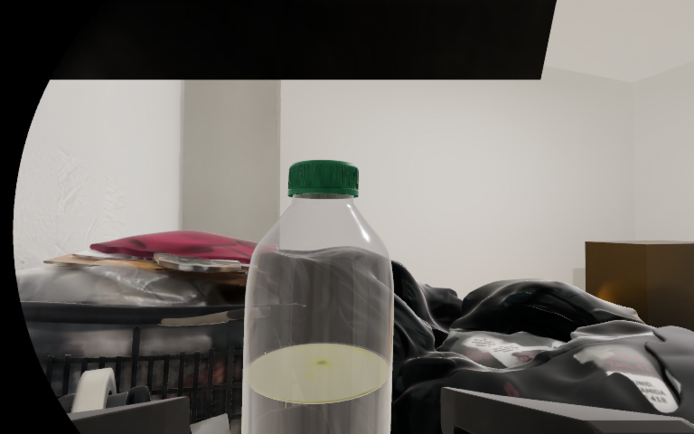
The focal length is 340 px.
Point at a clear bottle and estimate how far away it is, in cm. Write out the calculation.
Pixel: (341, 259)
Edge pixels: (244, 312), (393, 316)
Apparent size = sqrt((393 - 244)^2 + (316 - 312)^2) = 149 px
True size: about 8.0 cm
Depth = focal length * true size / apparent size = 340 * 8.0 / 149 = 18.3 cm
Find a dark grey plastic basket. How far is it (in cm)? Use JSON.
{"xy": [220, 422], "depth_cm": 32.7}
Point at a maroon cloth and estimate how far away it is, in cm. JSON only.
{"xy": [205, 241], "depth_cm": 46.0}
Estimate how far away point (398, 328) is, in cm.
38.4
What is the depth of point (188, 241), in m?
0.446
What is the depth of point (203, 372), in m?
0.364
